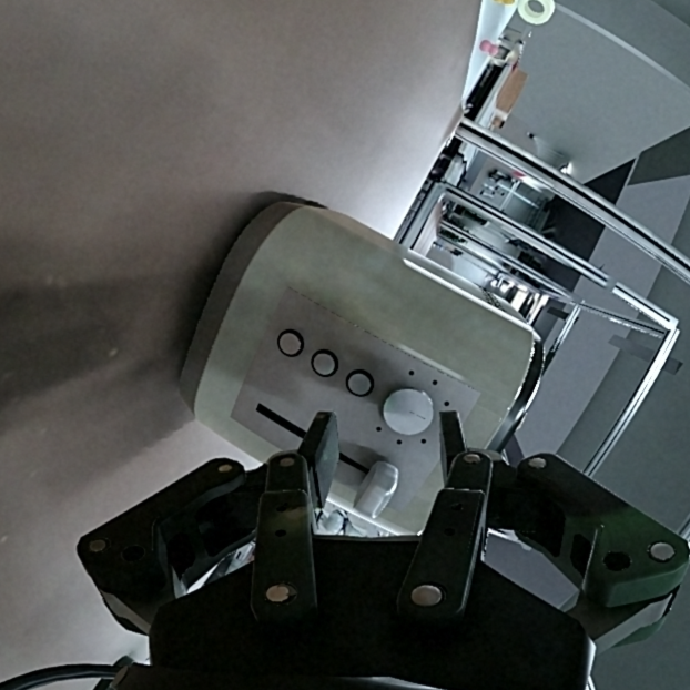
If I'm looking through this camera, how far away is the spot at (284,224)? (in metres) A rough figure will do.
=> About 0.20 m
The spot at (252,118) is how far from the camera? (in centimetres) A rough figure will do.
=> About 16 cm
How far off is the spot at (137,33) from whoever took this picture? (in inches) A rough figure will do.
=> About 3 in
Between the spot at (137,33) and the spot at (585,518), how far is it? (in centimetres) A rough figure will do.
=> About 17 cm
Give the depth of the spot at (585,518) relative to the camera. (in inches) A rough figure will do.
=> About 3 in
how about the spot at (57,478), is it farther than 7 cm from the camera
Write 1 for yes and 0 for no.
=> 1
